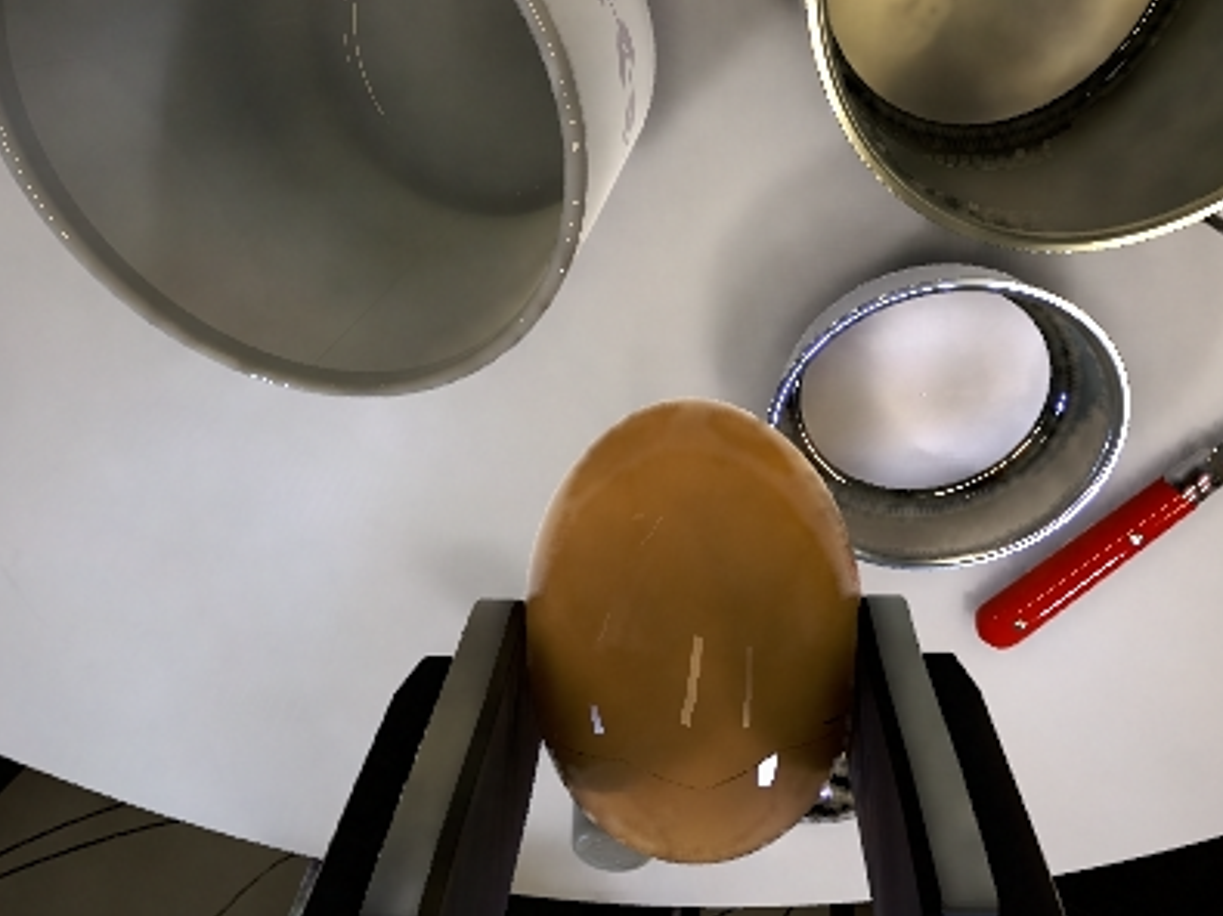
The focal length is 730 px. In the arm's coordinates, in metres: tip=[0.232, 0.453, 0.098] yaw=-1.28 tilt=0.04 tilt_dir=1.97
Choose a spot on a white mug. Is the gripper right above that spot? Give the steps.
White mug: pixel (456, 41)
Spot straight below the gripper: (699, 522)
Gap right in the picture ~ -0.063 m
Gap up in the picture ~ 0.058 m
Picture right, in the arm's axes = (cos(yaw), sin(yaw)) = (cos(-1.28), sin(-1.28)) = (0.287, -0.958)
Picture up, in the arm's axes = (-sin(yaw), cos(yaw)) = (0.958, 0.287)
Move = gap right * picture right + gap up * picture up = -0.063 * (0.287, -0.958) + 0.058 * (0.958, 0.287) = (0.037, 0.077) m
Target = tip + move = (0.232, 0.453) + (0.037, 0.077) = (0.269, 0.530) m
Distance to move = sqrt(0.037**2 + 0.077**2) = 0.085 m
Lined up (within 0.02 m)? 0.085 >= 0.02, so no
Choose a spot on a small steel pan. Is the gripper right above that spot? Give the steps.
Small steel pan: pixel (1001, 400)
Spot straight below the gripper: (699, 522)
Gap right in the picture ~ 0.088 m
Gap up in the picture ~ -0.043 m (measured parallel to the ground, though from here the point appears above the landing spot)
Picture right, in the arm's axes = (cos(yaw), sin(yaw)) = (cos(-1.28), sin(-1.28)) = (0.287, -0.958)
Picture up, in the arm's axes = (-sin(yaw), cos(yaw)) = (0.958, 0.287)
Move = gap right * picture right + gap up * picture up = 0.088 * (0.287, -0.958) + (-0.043) * (0.958, 0.287) = (-0.016, -0.097) m
Target = tip + move = (0.232, 0.453) + (-0.016, -0.097) = (0.216, 0.356) m
Distance to move = sqrt((-0.016)**2 + (-0.097)**2) = 0.098 m
Lined up (within 0.02 m)? 0.098 >= 0.02, so no
